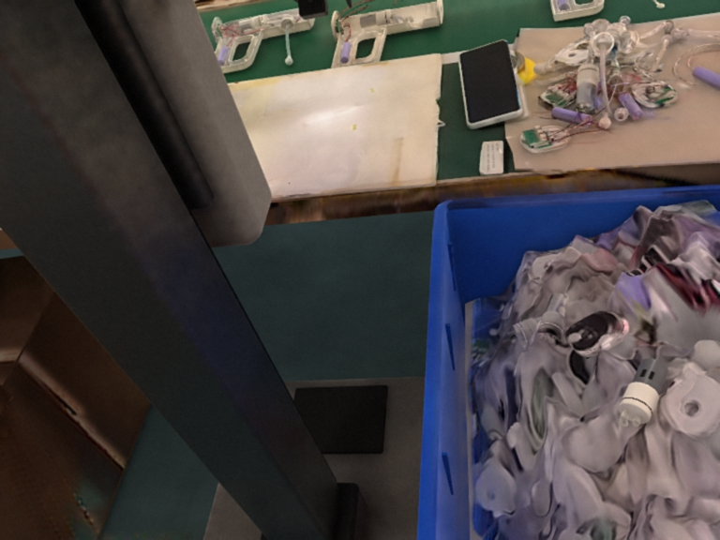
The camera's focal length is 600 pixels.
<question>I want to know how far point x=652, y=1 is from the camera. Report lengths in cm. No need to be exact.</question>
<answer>103</answer>
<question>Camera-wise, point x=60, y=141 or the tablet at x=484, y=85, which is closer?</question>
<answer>point x=60, y=141</answer>
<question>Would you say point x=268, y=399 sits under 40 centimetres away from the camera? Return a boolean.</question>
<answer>false</answer>
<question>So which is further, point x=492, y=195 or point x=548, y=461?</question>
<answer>point x=492, y=195</answer>
